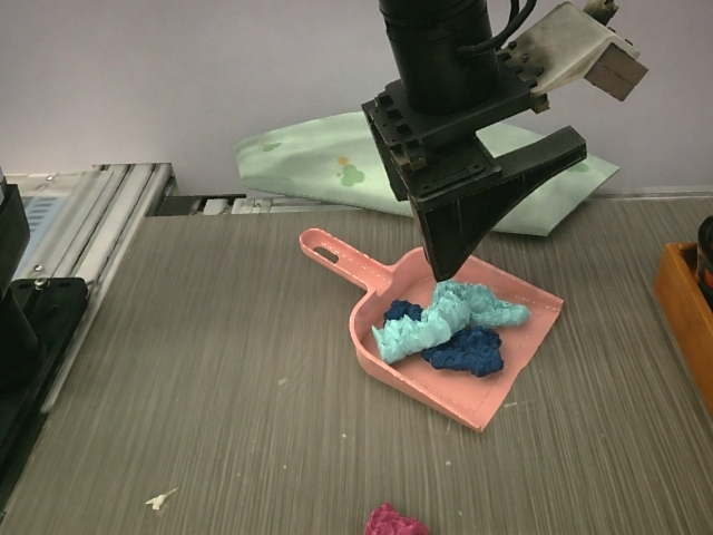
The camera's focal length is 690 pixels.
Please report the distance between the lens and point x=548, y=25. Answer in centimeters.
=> 42.2 cm
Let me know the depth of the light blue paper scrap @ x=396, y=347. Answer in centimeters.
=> 50.3 cm
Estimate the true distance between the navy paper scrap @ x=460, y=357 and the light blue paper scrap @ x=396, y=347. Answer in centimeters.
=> 4.7 cm
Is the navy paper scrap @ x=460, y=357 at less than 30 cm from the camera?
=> No
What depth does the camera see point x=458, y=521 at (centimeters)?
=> 42.3 cm
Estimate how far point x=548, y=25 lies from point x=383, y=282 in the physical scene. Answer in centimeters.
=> 23.0 cm
